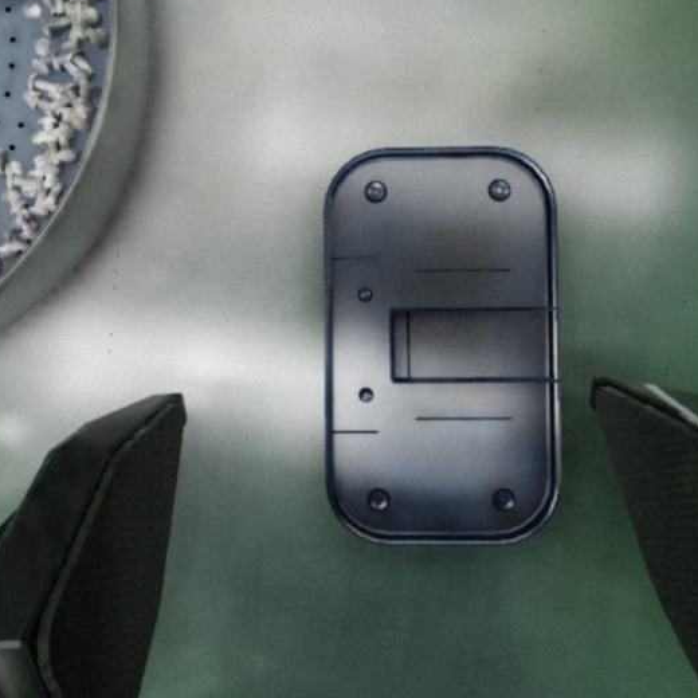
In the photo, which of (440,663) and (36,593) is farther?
(440,663)

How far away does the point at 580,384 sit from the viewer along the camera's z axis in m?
0.12

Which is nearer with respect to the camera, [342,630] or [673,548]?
[673,548]

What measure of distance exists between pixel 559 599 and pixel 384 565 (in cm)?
3.2

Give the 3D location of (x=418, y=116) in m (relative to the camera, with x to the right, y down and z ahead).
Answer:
(0.013, -0.043, 0.121)

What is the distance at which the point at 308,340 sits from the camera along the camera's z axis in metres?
0.12

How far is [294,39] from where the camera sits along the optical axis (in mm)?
120

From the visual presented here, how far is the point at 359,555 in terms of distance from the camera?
12.5 centimetres

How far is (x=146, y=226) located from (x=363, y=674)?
0.09 m

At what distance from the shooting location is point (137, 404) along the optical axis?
9.9cm

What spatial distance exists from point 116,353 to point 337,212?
48mm

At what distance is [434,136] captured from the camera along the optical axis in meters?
0.12

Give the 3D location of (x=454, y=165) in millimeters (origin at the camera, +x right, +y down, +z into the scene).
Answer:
(19, -33, 119)

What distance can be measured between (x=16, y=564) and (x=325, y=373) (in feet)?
0.21

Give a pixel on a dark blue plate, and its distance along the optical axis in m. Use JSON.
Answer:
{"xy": [408, 455], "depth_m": 0.122}

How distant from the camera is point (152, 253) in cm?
12.2

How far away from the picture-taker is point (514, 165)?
0.392 feet

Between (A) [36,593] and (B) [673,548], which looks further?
(B) [673,548]
